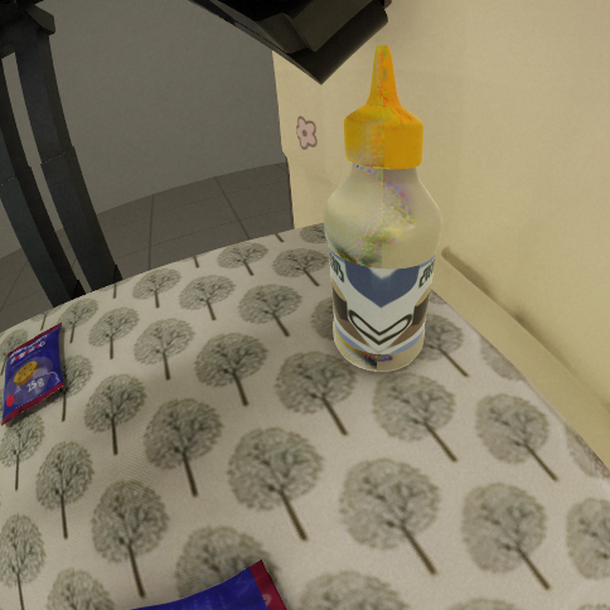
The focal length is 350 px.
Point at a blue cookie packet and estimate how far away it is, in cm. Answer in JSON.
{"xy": [22, 378], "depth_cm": 20.1}
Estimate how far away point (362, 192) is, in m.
0.14
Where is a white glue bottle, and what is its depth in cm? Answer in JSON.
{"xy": [369, 281], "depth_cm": 16.8}
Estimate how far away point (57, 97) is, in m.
0.33
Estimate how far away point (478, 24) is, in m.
0.15
